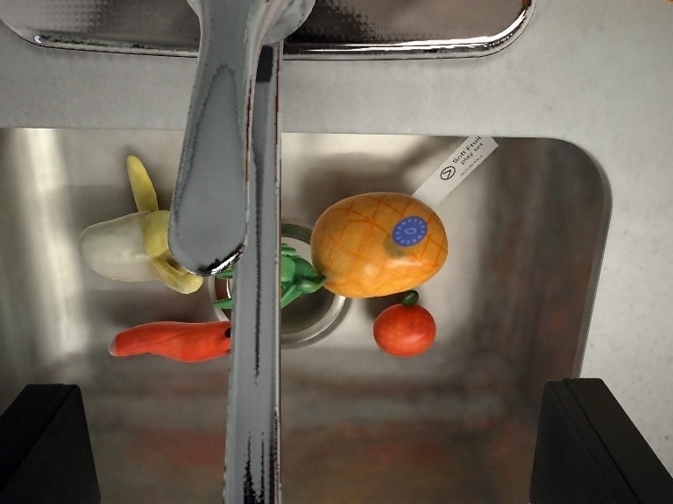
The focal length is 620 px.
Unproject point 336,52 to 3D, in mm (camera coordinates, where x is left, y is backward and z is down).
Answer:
(0, -298, -96)

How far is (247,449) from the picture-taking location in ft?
0.683

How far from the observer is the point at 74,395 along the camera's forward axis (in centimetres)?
8.2

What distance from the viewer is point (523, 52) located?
1.018 feet

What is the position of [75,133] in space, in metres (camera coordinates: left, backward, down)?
(0.196, -0.467, -0.089)

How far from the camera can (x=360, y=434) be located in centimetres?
52.7

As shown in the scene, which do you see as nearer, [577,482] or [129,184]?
[577,482]

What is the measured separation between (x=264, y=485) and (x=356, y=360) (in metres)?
0.348

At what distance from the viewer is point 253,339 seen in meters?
0.220

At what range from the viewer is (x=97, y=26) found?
289 mm

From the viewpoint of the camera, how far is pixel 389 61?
0.310m

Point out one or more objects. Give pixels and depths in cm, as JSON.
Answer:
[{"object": "orange toy fruit", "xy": [356, 262], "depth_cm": 42.7}, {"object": "toy strawberry", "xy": [392, 332], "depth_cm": 48.9}, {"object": "faucet", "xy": [229, 45], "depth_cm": 15.2}, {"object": "red toy watermelon slice", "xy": [174, 338], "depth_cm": 48.2}]

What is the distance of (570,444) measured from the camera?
74 millimetres

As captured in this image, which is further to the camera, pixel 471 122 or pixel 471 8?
pixel 471 122

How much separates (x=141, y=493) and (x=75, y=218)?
217 mm

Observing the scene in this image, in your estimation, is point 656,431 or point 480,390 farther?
point 480,390

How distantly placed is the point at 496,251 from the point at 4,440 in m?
0.474

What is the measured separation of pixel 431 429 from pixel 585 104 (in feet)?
1.041
